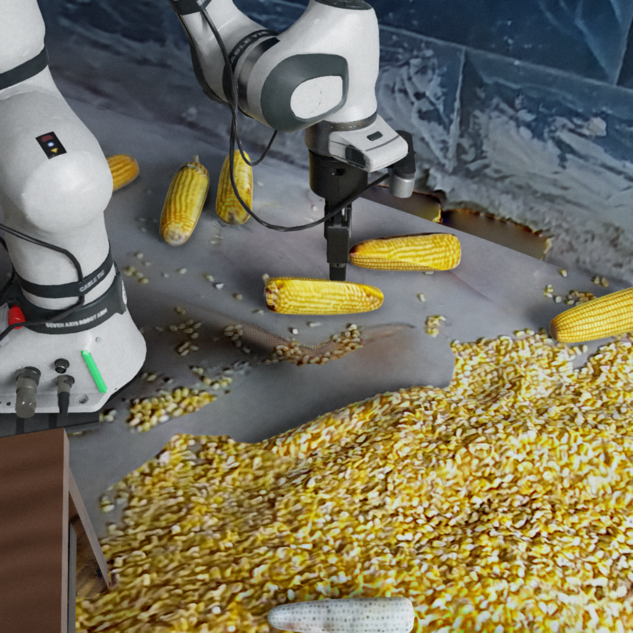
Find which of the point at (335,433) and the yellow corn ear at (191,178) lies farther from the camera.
The yellow corn ear at (191,178).

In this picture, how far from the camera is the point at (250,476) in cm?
103.4 cm.

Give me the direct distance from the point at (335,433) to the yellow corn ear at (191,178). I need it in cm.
53.5 cm.

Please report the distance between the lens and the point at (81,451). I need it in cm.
108.0 cm.

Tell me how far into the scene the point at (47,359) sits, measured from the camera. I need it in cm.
105.1 cm.

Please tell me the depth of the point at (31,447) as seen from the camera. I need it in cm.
80.0 cm.

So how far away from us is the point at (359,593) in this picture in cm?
87.0 cm.

